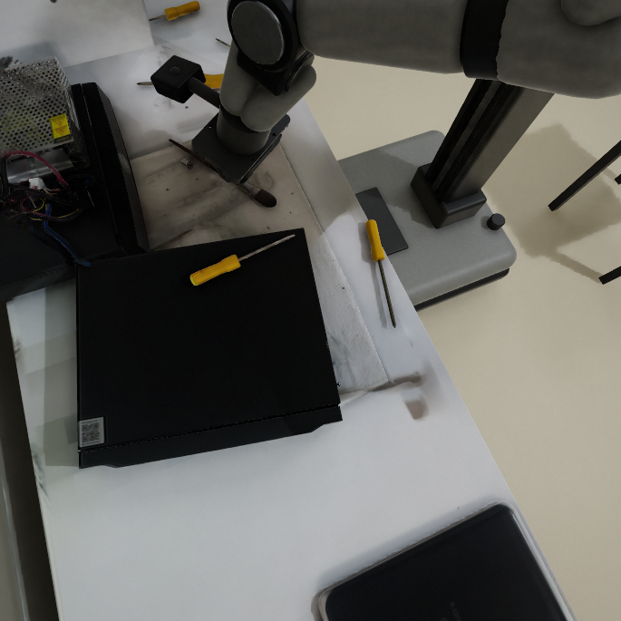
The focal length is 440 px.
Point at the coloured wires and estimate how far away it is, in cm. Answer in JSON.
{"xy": [25, 202], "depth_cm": 51.4}
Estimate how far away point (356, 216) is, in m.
0.584
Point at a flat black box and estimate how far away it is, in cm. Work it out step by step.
Pixel: (121, 458)
Opposite edges: (79, 465), (341, 414)
Span in the image = sqrt((341 - 79)^2 + (465 - 414)^2) = 267 px
True span: about 25.7 cm
Depth = focal length * true span / span in the image = 440 * 25.7 / 267 = 42.4 cm
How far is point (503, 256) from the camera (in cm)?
117.9
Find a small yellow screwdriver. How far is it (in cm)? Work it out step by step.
Pixel: (219, 269)
Opposite edges: (191, 280), (294, 235)
Span in the image = sqrt((294 - 191)^2 + (280 - 235)^2) = 112 px
True span: about 12.4 cm
Depth = focal length * true span / span in the image = 440 * 12.4 / 112 = 48.7 cm
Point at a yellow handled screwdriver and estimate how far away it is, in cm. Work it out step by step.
Pixel: (372, 234)
Opposite edges: (369, 220), (396, 327)
Span in the image = sqrt((396 - 369)^2 + (327 - 220)^2) = 110 px
True span: about 14.0 cm
Depth = focal length * true span / span in the image = 440 * 14.0 / 110 = 56.0 cm
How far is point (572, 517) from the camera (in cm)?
113.0
